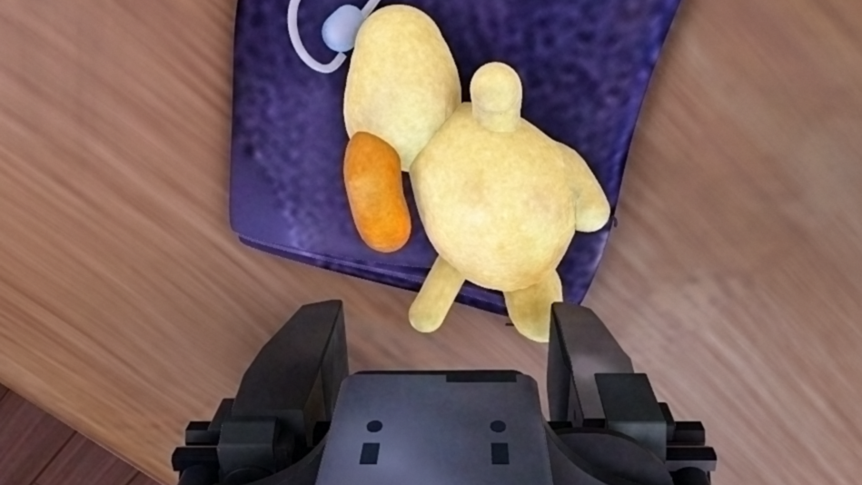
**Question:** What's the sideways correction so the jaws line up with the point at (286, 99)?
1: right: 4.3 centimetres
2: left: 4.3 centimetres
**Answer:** 2

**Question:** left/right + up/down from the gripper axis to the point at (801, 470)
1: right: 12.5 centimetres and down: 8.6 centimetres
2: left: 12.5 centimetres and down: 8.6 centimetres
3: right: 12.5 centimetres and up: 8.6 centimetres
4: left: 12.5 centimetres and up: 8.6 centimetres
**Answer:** 1

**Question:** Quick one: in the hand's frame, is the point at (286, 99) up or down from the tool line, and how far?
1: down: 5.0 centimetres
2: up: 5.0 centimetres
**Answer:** 2

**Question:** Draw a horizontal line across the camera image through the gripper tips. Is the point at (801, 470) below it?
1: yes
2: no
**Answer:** 1

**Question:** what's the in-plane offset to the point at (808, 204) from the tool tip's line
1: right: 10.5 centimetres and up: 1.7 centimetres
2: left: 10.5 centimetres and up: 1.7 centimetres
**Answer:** 1

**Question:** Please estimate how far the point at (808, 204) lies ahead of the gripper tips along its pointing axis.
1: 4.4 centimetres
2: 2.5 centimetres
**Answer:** 1

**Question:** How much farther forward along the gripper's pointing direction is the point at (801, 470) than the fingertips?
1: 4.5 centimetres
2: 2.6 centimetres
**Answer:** 1

